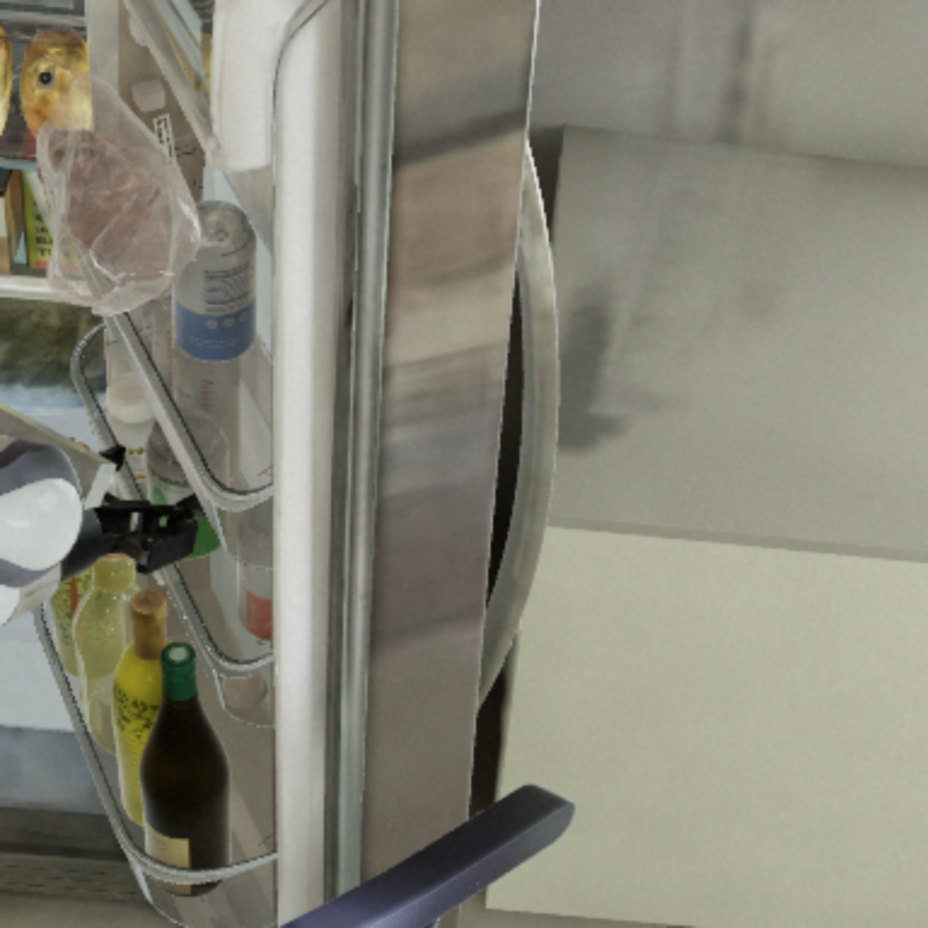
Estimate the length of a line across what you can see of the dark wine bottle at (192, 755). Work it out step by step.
Real size ≈ 6.7 cm
Opposite edges: (143, 755), (226, 755)
Size in the image = 226 - 143 = 83 px
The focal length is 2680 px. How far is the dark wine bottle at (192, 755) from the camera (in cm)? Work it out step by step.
Depth = focal length · real size / size in the image = 2680 · 6.7 / 83 = 216.3 cm
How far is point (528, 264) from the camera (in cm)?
183.3
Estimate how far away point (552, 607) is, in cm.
269.8
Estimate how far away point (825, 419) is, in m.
2.735
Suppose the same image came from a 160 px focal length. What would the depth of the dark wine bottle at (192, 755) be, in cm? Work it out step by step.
Depth = focal length · real size / size in the image = 160 · 6.7 / 83 = 12.9 cm
